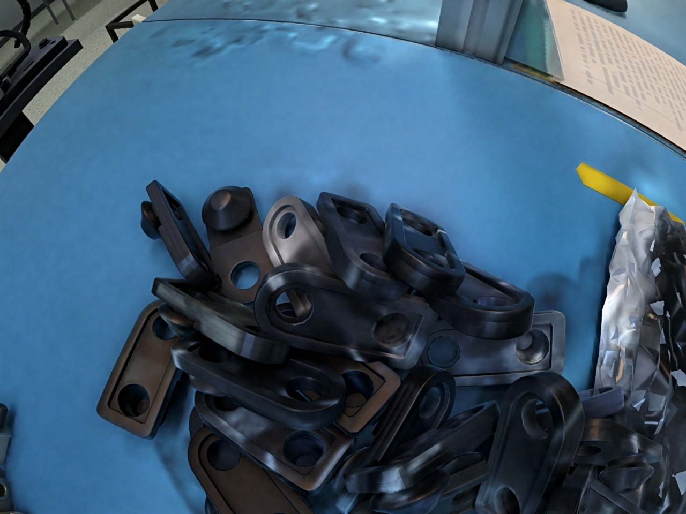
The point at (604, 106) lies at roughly 5.9 inches from the camera.
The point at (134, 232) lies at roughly 5.0 inches from the camera.
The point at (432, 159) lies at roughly 5.3 inches from the camera.
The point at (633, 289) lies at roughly 3.8 inches from the camera.
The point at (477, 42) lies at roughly 6.3 inches from the camera.
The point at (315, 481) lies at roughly 2.8 inches from the camera.
